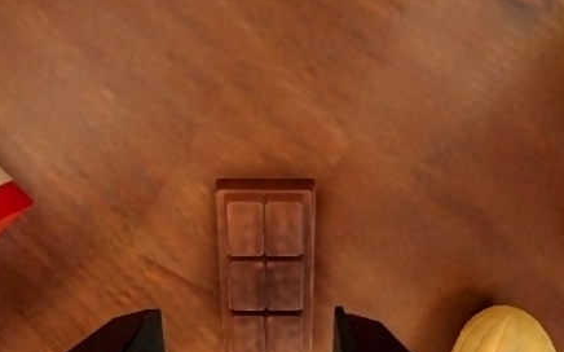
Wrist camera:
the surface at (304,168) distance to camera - 115 mm
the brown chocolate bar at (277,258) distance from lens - 114 mm
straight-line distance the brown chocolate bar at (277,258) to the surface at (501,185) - 77 mm
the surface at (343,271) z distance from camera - 125 mm
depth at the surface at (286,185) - 111 mm
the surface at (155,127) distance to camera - 112 mm
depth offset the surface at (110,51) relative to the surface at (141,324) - 24 mm
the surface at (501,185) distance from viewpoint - 115 mm
